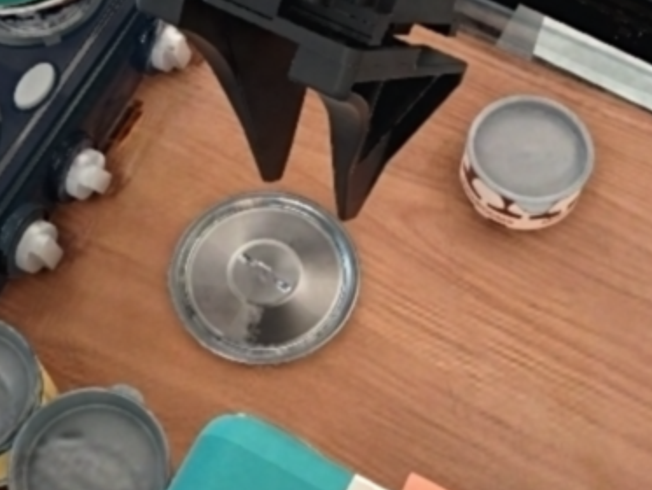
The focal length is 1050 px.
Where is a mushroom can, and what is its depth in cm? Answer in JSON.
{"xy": [497, 207], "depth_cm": 55.0}
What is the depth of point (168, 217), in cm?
56.8
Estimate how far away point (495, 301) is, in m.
0.544
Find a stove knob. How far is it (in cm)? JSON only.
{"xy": [42, 254], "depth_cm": 53.0}
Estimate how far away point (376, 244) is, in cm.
56.0
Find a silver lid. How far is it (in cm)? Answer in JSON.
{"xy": [301, 279], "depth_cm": 54.6}
